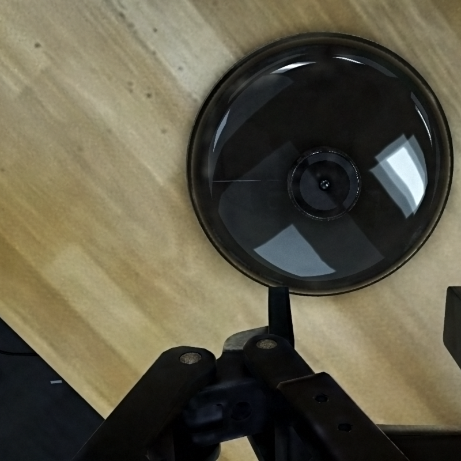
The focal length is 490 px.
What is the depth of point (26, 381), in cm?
115.7
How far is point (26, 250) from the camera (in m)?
0.250
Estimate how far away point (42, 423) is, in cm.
118.8
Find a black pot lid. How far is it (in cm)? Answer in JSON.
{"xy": [344, 170], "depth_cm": 20.1}
